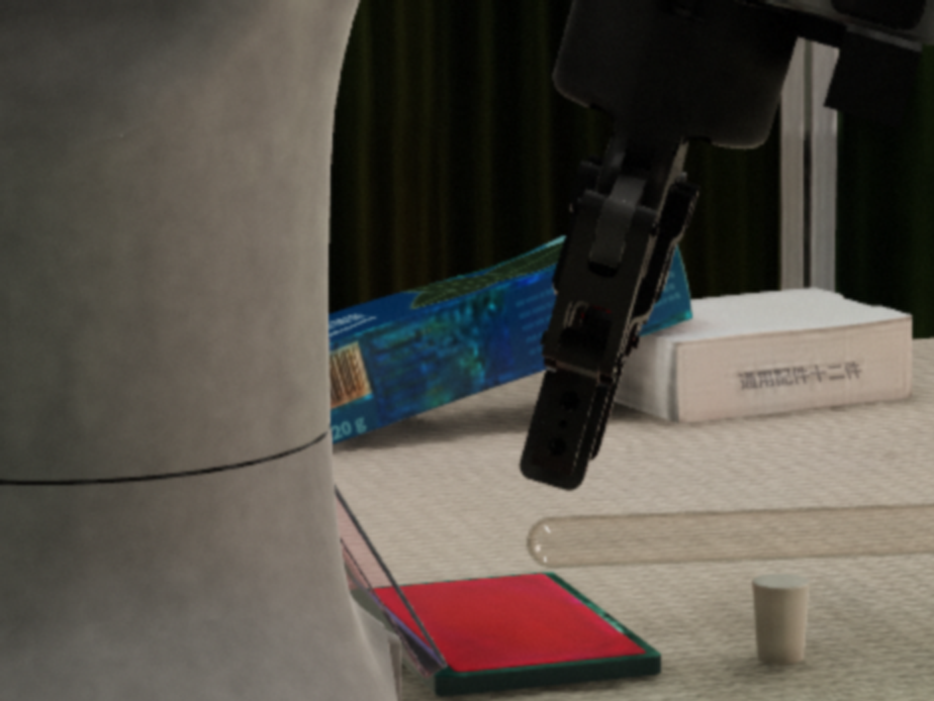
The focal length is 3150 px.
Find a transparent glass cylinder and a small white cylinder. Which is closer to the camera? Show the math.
Transparent glass cylinder: pixel (794, 537), depth ≈ 120.5 cm
Small white cylinder: pixel (778, 634), depth ≈ 107.2 cm
Depths: 107.2 < 120.5
Answer: small white cylinder
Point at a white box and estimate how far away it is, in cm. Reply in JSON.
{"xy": [873, 343], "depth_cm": 151.2}
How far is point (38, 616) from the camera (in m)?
0.679
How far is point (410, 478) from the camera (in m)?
1.361
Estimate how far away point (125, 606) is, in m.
0.682
